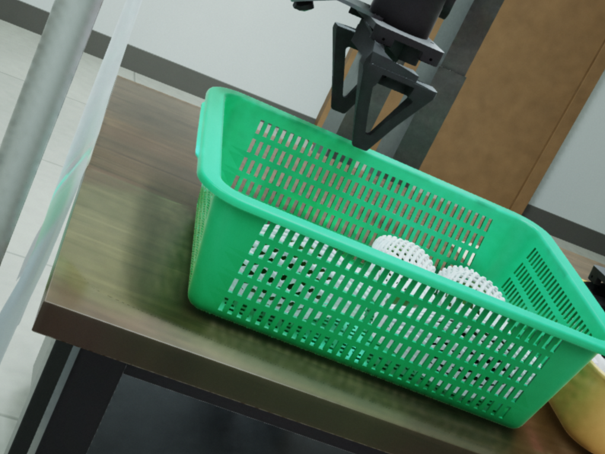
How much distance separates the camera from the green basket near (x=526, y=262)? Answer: 38.1 inches.
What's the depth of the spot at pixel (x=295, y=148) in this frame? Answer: 49.7 inches.
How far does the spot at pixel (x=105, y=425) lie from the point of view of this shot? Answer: 57.9 inches.
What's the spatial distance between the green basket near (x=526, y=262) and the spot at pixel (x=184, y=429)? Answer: 29.1 inches.
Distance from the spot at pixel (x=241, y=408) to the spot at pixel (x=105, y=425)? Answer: 28.6 inches.
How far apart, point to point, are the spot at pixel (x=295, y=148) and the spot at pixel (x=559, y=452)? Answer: 21.7 inches.
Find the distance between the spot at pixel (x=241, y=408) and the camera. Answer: 31.3 inches.
